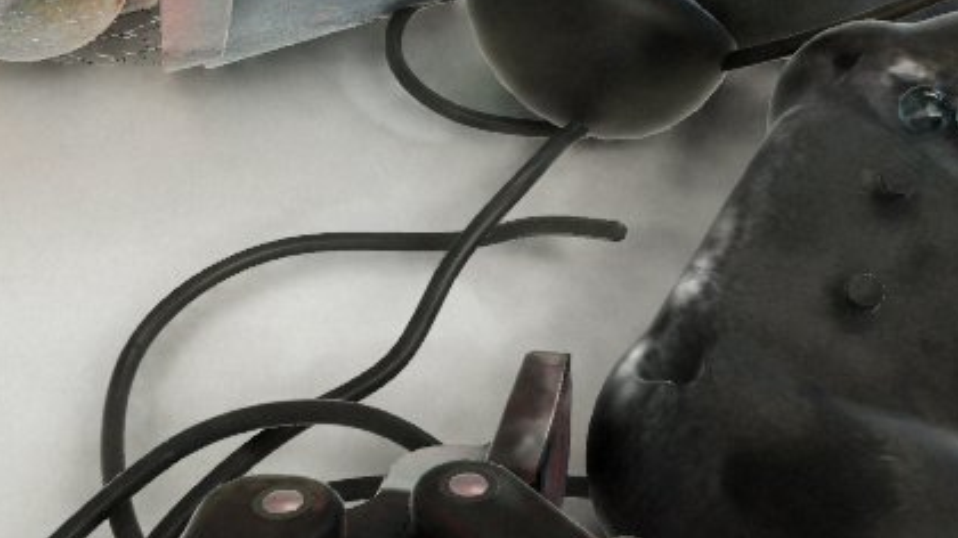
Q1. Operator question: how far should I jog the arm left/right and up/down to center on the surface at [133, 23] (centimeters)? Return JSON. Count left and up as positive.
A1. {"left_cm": 15.7, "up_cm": 4.6}

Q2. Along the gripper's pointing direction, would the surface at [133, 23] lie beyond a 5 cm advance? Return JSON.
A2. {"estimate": true}

